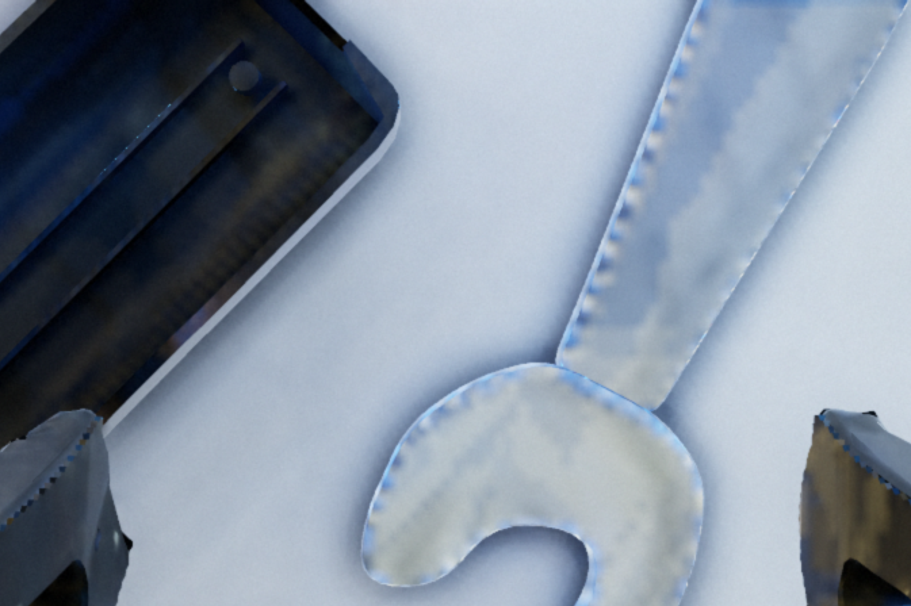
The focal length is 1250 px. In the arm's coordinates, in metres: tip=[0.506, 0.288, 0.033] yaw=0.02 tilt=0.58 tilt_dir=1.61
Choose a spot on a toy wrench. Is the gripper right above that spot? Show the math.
Toy wrench: at (792, 92)
Going straight down, the gripper lands at: (442, 410)
Gap right in the picture ≈ 0.054 m
Gap up in the picture ≈ 0.050 m
Picture right, in the arm's axes = (cos(yaw), sin(yaw)) = (cos(0.02), sin(0.02)) = (1.000, 0.020)
Picture up, in the arm's axes = (-sin(yaw), cos(yaw)) = (-0.020, 1.000)
Move = gap right * picture right + gap up * picture up = 0.054 * (1.000, 0.020) + 0.050 * (-0.020, 1.000) = (0.053, 0.051) m
Goal = tip + move = (0.506, 0.288) + (0.053, 0.051) = (0.559, 0.339) m
Distance to move = sqrt(0.053^2 + 0.051^2) = 0.074 m
Lined up (within 0.02 m)? 0.074 >= 0.02, so no
